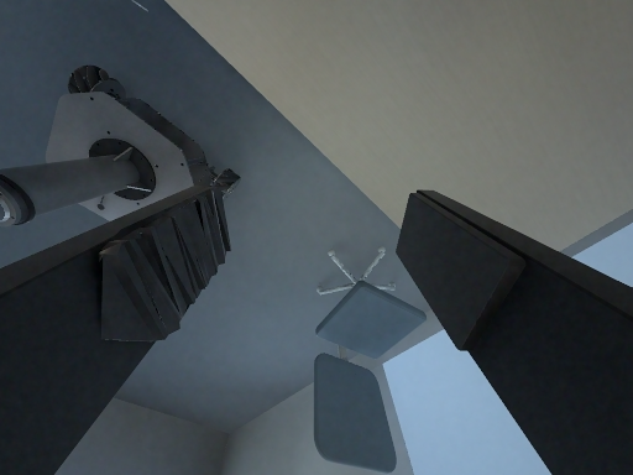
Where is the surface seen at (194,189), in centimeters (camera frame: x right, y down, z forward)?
(-4.2, -1.7, 7.0)

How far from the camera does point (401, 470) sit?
48.37 inches

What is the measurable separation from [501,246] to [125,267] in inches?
2.91

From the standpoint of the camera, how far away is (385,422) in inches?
38.65

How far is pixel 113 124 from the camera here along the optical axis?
0.770 meters

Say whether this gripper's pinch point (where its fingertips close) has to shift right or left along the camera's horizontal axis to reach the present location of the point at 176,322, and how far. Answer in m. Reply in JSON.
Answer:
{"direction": "left", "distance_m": 0.036}

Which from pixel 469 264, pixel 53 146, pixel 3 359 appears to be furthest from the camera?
pixel 53 146

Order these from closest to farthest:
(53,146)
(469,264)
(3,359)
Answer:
(3,359)
(469,264)
(53,146)

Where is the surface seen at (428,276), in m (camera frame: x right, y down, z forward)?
(0.035, 0.012, 0.063)

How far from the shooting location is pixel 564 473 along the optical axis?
30 mm

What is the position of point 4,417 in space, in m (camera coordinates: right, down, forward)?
(-0.040, 0.023, 0.026)

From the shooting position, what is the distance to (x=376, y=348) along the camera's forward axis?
1.193m

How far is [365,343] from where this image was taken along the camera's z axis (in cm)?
117.0

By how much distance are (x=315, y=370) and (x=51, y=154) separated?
1.483 metres

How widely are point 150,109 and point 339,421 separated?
1.589m

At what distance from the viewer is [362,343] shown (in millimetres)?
1170

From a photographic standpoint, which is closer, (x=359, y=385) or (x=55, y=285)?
(x=55, y=285)

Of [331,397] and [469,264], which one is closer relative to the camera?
[469,264]

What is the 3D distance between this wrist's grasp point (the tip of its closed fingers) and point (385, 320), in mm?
1158

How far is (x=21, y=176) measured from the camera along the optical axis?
0.523 meters

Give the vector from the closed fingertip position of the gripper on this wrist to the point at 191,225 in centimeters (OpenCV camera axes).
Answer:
(-3.6, 0.3, -2.3)

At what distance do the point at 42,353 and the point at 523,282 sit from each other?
3.11 inches

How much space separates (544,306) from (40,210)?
0.960 metres

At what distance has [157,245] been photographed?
0.046m

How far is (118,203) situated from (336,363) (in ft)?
4.370

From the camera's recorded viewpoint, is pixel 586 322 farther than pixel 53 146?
No

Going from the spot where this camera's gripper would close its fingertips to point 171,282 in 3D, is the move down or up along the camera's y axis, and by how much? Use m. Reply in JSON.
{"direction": "down", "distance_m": 0.017}
